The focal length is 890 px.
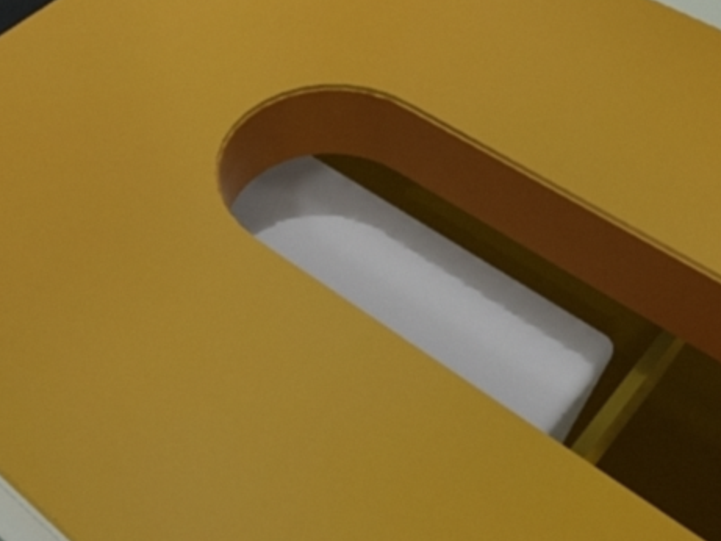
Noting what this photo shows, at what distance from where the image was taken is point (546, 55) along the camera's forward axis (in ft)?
0.523

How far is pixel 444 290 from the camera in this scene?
0.166 meters

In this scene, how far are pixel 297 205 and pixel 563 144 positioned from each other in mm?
53

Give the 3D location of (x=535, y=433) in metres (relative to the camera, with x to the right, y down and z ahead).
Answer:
(0.022, 0.021, 0.115)

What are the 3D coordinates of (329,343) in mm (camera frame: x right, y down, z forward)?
(-5, 10, 121)

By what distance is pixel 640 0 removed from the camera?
0.556 feet

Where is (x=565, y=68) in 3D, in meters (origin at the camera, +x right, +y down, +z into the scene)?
(0.033, -0.033, 0.158)

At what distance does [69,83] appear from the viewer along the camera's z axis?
5.90 inches

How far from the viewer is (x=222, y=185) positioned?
0.481 ft

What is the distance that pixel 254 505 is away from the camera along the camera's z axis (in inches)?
4.17

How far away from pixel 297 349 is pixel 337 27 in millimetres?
67

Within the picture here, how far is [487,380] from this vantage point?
15.4 centimetres

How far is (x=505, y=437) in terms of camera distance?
0.114m

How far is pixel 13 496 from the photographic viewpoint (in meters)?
0.112
